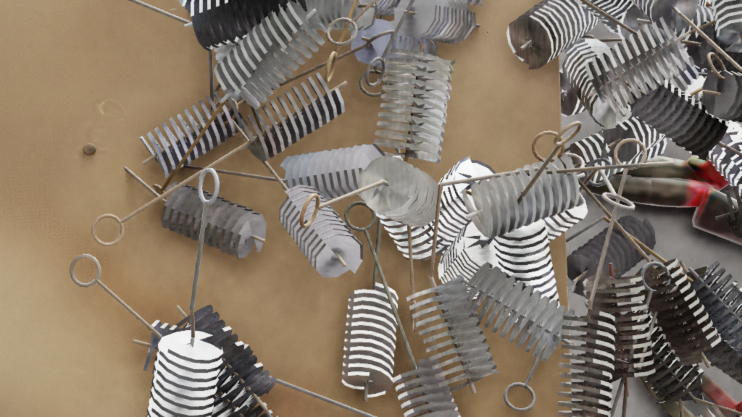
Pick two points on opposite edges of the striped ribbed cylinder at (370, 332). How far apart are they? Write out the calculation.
Real size ≈ 1.9 cm
Endpoints: (345, 330), (395, 334)
Size in the image = √((395 − 345)² + (334 − 330)²) = 50 px
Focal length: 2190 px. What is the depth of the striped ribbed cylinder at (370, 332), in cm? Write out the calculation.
Depth = focal length × real size ÷ size in the image = 2190 × 1.9 ÷ 50 = 83.2 cm
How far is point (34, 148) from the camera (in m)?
0.871
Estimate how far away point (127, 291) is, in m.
0.844
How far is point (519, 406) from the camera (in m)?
0.833
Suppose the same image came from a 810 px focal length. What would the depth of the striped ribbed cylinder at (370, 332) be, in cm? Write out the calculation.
Depth = focal length × real size ÷ size in the image = 810 × 1.9 ÷ 50 = 30.8 cm
